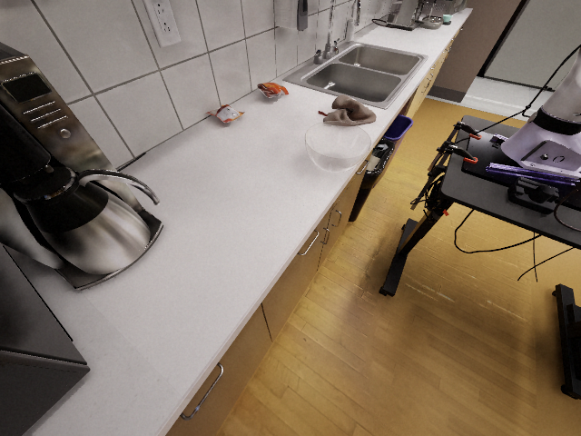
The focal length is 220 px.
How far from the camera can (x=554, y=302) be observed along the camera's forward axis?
4.357ft

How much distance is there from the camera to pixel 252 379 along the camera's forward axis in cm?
108.3

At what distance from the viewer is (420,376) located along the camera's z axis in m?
1.097

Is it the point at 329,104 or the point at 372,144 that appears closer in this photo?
the point at 372,144

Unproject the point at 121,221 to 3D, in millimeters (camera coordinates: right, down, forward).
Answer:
(-339, 6, 449)

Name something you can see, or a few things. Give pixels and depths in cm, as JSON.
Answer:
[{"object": "steel coffee carafe", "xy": [83, 217], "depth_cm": 39.3}, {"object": "dispenser", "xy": [301, 15], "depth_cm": 95.8}, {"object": "espresso machine", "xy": [413, 13], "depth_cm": 168.2}, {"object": "bowl", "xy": [331, 145], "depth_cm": 77.2}, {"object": "brown towel", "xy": [363, 117], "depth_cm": 89.1}, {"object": "cabinet door", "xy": [283, 294], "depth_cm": 80.6}]

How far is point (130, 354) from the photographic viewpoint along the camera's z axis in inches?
15.77

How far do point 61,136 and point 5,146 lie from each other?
7.7 centimetres

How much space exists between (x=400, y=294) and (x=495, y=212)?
2.728 feet

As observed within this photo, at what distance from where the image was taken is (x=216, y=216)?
596mm

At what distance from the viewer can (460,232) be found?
162.8 centimetres

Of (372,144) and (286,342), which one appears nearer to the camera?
(372,144)

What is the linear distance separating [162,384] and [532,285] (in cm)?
199.5

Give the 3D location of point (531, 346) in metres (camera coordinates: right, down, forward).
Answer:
(1.272, 0.678, 1.183)

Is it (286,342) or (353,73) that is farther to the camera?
(353,73)

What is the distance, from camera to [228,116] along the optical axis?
861 millimetres

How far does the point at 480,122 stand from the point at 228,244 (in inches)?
46.73

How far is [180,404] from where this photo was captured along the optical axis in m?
0.360
